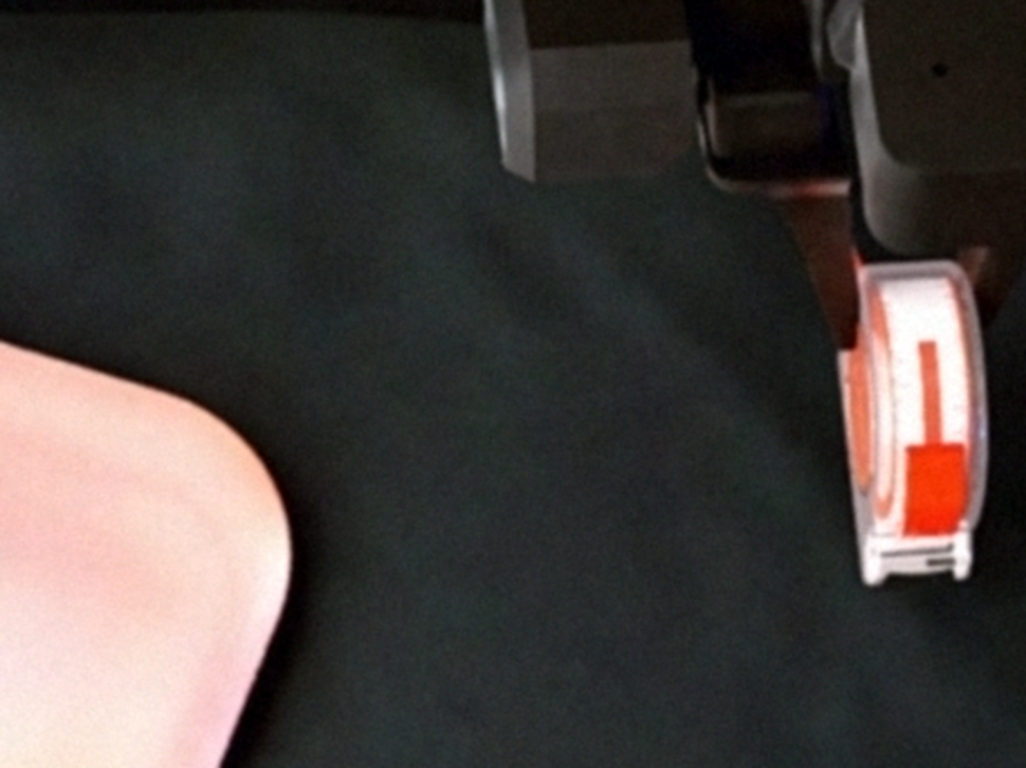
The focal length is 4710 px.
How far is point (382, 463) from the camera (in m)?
1.119
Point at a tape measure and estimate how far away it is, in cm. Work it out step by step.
Pixel: (935, 362)
Endpoints: (904, 263), (925, 588)
Size in pixels = sqrt((925 - 904)^2 + (588 - 263)^2) = 326 px
Actual size ≈ 7.5 cm
Distance from the camera = focal length * actual size / size in pixels = 4710 * 7.5 / 326 = 108.4 cm
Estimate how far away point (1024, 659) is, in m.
1.097
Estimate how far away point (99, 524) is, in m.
1.112
